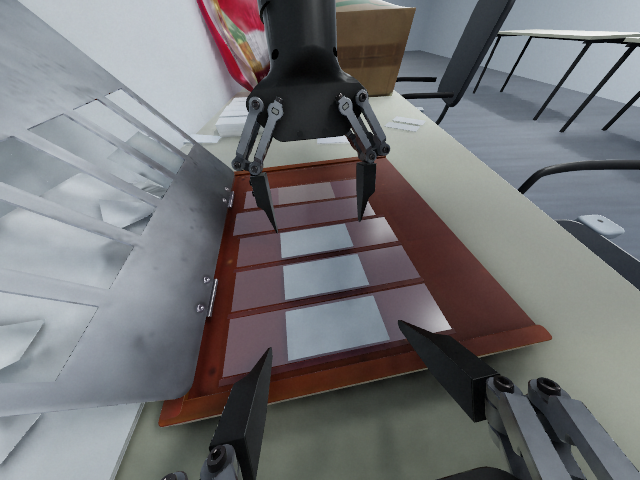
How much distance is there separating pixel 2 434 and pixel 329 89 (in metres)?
0.311

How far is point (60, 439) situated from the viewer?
0.398 ft

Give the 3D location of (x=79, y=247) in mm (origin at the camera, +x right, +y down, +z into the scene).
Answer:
(-191, 6, 151)

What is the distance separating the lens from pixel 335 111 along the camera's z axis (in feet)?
0.487

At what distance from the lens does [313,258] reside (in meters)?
0.197

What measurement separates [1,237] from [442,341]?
0.285 m

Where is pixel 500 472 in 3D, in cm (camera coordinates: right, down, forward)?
(4.7, 6.0, 4.9)

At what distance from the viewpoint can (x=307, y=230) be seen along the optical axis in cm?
22.0

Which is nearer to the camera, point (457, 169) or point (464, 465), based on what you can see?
point (464, 465)

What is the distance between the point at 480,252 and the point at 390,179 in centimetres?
14.9

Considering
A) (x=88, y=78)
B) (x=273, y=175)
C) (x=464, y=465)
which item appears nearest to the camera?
(x=464, y=465)

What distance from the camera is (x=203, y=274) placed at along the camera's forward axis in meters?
0.170

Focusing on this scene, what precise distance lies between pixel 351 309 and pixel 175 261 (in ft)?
0.490

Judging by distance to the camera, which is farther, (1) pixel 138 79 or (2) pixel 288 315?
(1) pixel 138 79

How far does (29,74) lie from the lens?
141 mm

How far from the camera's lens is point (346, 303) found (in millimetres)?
162

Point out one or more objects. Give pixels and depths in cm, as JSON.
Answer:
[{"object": "slotted board", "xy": [150, 353], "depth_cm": 11.5}, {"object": "translucent film", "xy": [256, 248], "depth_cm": 20.6}, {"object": "white strip", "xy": [335, 276], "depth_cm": 17.9}]

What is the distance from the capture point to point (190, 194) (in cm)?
20.6
